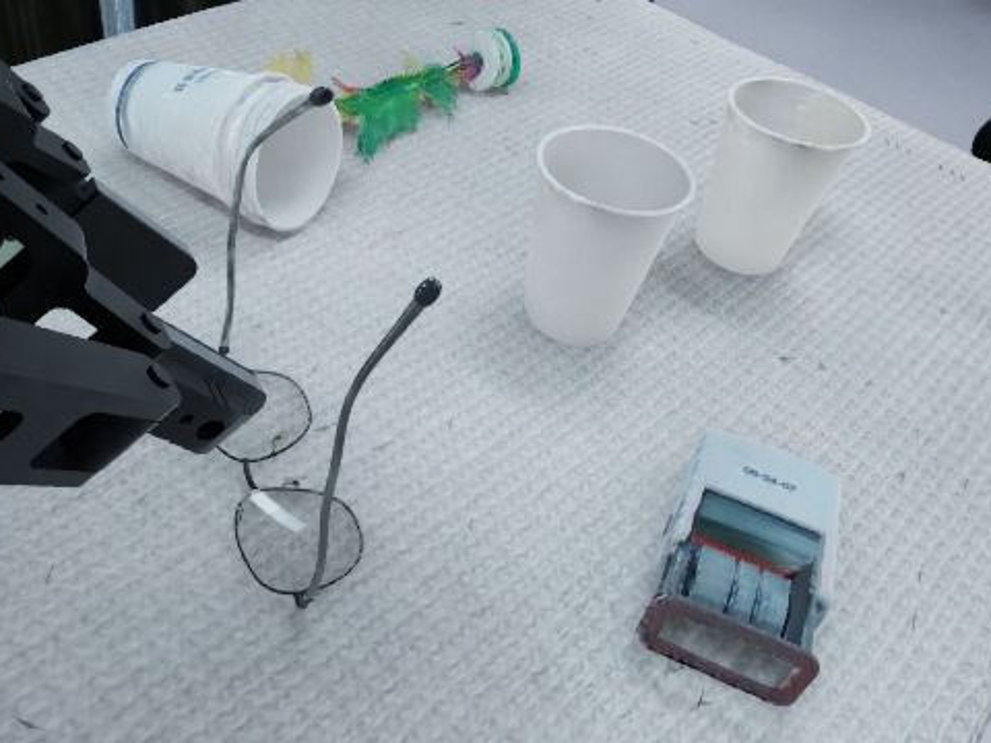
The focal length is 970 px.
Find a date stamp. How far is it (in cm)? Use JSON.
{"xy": [742, 506], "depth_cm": 39.6}
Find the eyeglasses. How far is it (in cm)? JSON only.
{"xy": [290, 545], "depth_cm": 37.7}
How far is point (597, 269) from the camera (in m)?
0.45
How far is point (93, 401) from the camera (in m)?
0.15
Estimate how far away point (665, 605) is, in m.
0.35
